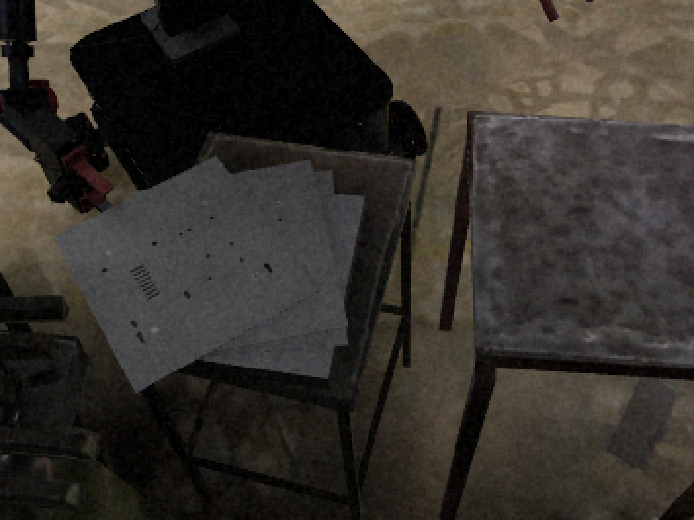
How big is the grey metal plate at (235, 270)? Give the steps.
Real span ≈ 25.8 cm
Edges: (93, 315), (263, 221)
Apparent span = √((263 − 93)² + (315 − 221)²) = 194 px
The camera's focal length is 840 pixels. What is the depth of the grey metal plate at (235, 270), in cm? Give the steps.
Depth = focal length × real span ÷ apparent span = 840 × 25.8 ÷ 194 = 111.7 cm
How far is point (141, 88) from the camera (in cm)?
182.0
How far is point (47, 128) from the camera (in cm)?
118.8
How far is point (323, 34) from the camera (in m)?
1.874
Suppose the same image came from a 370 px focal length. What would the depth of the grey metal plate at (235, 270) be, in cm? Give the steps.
Depth = focal length × real span ÷ apparent span = 370 × 25.8 ÷ 194 = 49.2 cm
